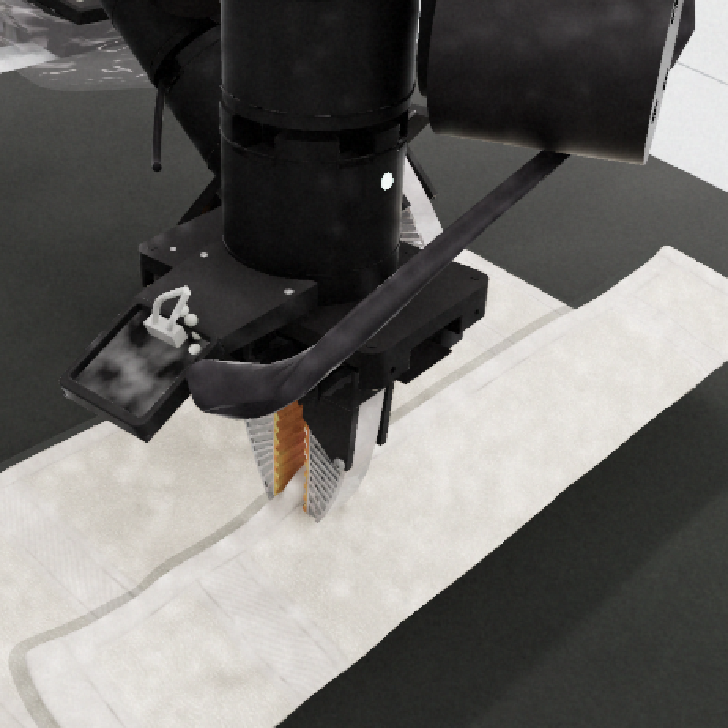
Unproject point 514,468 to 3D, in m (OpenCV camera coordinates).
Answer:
(0.061, 0.042, 0.480)

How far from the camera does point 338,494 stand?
1.361ft

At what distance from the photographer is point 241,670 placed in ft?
1.239

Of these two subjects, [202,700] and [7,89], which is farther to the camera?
[7,89]

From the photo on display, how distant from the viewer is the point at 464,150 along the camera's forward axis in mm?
872

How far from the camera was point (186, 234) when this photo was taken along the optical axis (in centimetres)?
40.0

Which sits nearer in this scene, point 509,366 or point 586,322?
point 509,366

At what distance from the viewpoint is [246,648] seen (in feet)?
1.260

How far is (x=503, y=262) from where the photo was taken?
2.460ft

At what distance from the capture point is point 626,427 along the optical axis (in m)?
0.528

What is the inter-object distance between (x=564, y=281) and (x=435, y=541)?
13.46 inches

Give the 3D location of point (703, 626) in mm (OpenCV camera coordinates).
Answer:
(148, 115, 525)

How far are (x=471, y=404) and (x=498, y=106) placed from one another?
0.686 ft

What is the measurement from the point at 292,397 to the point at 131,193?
454 mm

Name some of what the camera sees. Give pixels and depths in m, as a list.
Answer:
- clear plastic bag (40, 51): 0.820 m

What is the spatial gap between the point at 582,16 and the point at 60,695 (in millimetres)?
245

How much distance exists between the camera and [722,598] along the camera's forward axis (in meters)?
0.543

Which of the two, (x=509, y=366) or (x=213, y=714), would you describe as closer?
(x=213, y=714)
